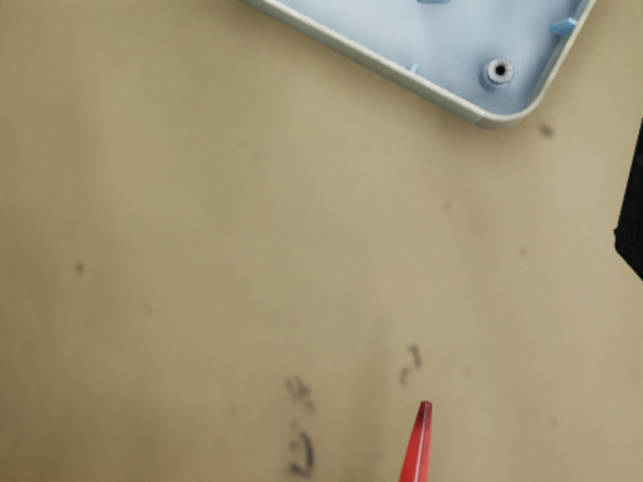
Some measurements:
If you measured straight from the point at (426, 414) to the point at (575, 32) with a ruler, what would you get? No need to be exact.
11 cm.
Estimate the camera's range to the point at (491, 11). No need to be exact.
20 cm.
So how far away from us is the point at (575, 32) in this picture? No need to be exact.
19 cm.
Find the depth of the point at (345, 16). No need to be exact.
20 cm.
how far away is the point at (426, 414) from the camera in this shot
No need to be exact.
16 cm.
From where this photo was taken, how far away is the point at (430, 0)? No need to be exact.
20 cm.
